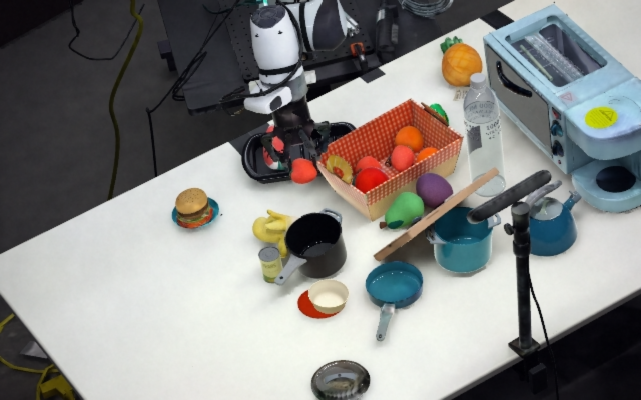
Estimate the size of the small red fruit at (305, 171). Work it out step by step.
Actual size ≈ 5.2 cm
Edge pixels: (291, 169), (317, 173)
Apparent size = sqrt((317 - 291)^2 + (173 - 169)^2) = 26 px
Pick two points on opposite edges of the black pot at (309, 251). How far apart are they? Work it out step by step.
Actual size ≈ 13.0 cm
Edge pixels: (302, 216), (313, 278)
Apparent size = sqrt((313 - 302)^2 + (278 - 216)^2) = 63 px
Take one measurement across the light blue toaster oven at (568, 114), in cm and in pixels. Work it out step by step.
Actual size ≈ 25.0 cm
Edge pixels: (536, 144), (622, 65)
Apparent size = sqrt((622 - 536)^2 + (144 - 65)^2) = 117 px
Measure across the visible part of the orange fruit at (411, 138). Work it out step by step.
Actual size ≈ 5.7 cm
Edge pixels: (396, 134), (422, 142)
Apparent size = sqrt((422 - 396)^2 + (142 - 134)^2) = 27 px
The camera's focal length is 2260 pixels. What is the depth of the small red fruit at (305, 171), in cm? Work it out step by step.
Depth = focal length * actual size / apparent size = 2260 * 5.2 / 26 = 452.0 cm
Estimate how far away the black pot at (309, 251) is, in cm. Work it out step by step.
Depth = focal length * actual size / apparent size = 2260 * 13.0 / 63 = 466.3 cm
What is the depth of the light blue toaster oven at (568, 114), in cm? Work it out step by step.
Depth = focal length * actual size / apparent size = 2260 * 25.0 / 117 = 482.9 cm
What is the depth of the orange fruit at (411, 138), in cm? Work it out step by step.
Depth = focal length * actual size / apparent size = 2260 * 5.7 / 27 = 477.1 cm
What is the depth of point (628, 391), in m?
5.242
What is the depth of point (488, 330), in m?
4.375
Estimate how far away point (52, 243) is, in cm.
472.2
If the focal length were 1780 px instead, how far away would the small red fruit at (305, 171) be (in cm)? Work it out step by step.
Depth = focal length * actual size / apparent size = 1780 * 5.2 / 26 = 356.0 cm
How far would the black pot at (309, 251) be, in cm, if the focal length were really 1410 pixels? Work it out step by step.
Depth = focal length * actual size / apparent size = 1410 * 13.0 / 63 = 291.0 cm
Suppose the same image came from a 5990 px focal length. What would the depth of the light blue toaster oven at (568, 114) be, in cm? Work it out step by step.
Depth = focal length * actual size / apparent size = 5990 * 25.0 / 117 = 1279.9 cm
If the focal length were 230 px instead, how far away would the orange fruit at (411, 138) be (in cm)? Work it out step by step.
Depth = focal length * actual size / apparent size = 230 * 5.7 / 27 = 48.6 cm
